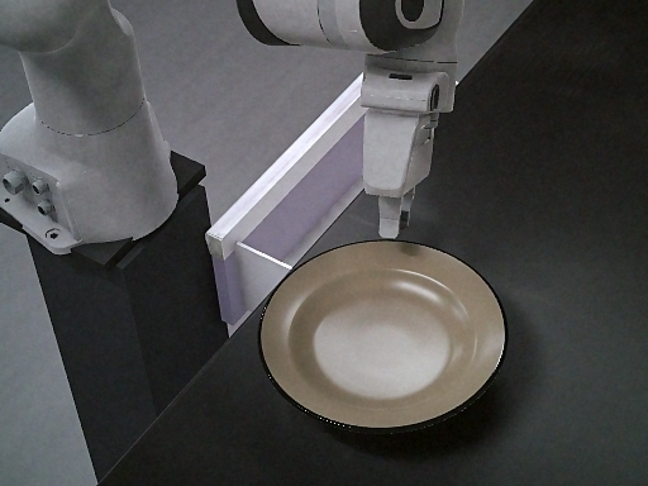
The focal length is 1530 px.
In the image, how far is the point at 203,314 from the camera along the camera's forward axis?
175.1 centimetres

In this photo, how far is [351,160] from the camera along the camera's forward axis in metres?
1.869

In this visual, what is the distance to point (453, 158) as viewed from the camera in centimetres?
162.7

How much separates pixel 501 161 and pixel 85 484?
97.4 centimetres

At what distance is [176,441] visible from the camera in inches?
54.88

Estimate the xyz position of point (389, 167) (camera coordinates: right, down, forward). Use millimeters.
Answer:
(58, -67, 1362)

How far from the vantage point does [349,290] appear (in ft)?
4.790

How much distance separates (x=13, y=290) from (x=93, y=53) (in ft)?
4.036

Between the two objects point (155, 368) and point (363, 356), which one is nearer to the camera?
point (363, 356)

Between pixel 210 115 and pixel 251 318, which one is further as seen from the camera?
pixel 210 115

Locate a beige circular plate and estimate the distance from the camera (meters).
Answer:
[342,318], 1.444 meters

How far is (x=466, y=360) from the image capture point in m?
1.387

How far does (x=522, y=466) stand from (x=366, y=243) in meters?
0.267

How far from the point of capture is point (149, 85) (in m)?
2.915

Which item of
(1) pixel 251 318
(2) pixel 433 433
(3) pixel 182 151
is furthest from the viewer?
(3) pixel 182 151

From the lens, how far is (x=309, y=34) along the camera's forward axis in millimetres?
1365

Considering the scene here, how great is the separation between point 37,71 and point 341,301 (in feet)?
1.178

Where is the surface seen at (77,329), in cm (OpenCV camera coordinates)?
(-27.7, 9.8, 172.3)
